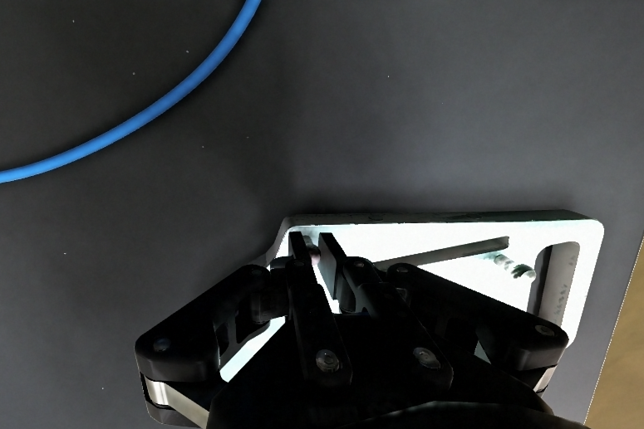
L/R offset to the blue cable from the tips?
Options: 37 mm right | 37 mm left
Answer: 37 mm left
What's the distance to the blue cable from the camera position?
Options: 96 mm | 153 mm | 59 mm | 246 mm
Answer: 153 mm
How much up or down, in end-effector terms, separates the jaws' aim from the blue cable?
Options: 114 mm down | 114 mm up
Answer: 114 mm up
